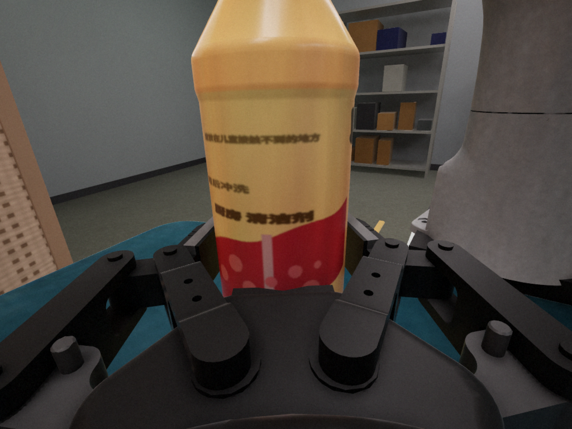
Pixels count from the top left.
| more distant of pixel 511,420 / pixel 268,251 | pixel 268,251 |
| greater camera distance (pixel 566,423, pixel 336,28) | pixel 336,28 |
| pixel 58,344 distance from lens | 2.6 inches |
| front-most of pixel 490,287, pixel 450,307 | pixel 490,287 |
